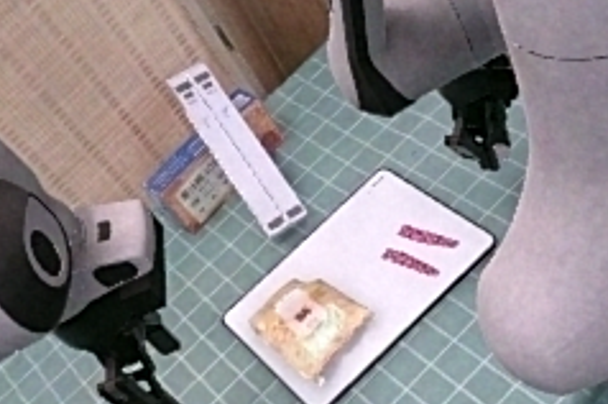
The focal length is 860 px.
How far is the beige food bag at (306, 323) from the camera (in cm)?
102.8
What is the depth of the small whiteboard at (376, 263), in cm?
107.1
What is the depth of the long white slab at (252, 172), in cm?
122.5
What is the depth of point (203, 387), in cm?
106.0
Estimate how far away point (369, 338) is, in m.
1.00
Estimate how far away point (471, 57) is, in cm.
73.8
